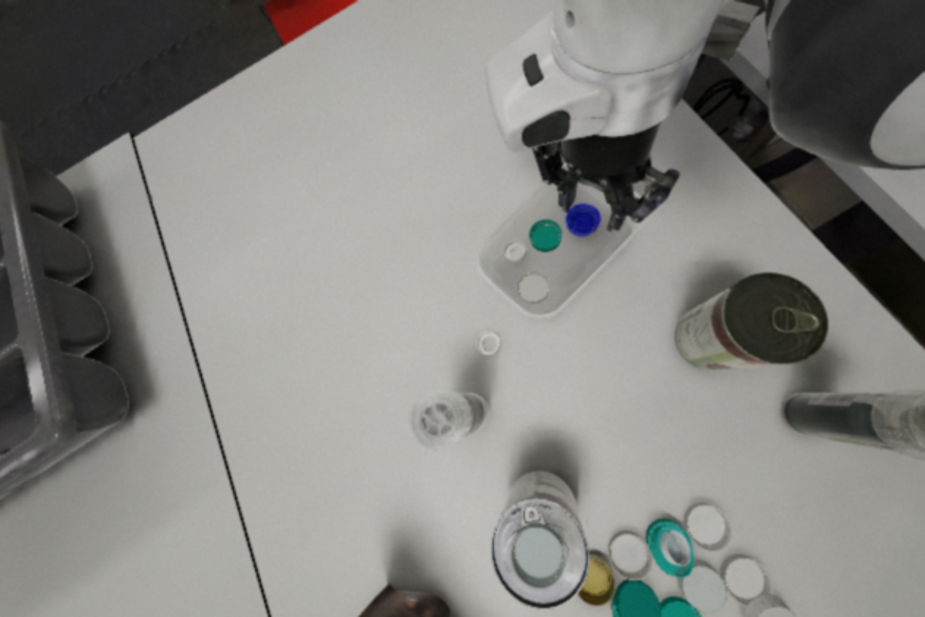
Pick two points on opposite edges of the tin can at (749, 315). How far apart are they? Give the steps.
Actual size ≈ 7.5 cm
Endpoints: (745, 277), (755, 366)
Size in the image = √((755 − 745)² + (366 − 277)²) = 90 px
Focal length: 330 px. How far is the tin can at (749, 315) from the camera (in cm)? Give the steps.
Distance = focal length × actual size ÷ size in the image = 330 × 7.5 ÷ 90 = 27.5 cm
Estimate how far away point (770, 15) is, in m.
0.131
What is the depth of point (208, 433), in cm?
43.6
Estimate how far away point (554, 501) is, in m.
0.263
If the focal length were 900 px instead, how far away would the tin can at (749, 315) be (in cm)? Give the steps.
Distance = focal length × actual size ÷ size in the image = 900 × 7.5 ÷ 90 = 75.0 cm
